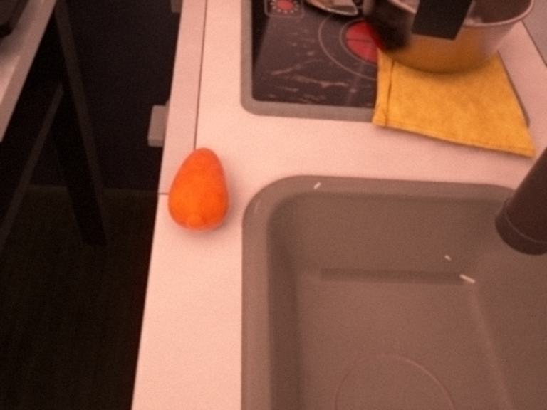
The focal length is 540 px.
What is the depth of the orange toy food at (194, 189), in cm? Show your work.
True span: about 3.0 cm
Opposite edges: (169, 189), (228, 189)
Span in the image = 228 - 169 = 59 px
Depth = focal length * true span / span in the image = 540 * 3.0 / 59 = 27.5 cm
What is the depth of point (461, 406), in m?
0.301
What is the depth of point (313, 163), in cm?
33.4
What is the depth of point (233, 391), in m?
0.242
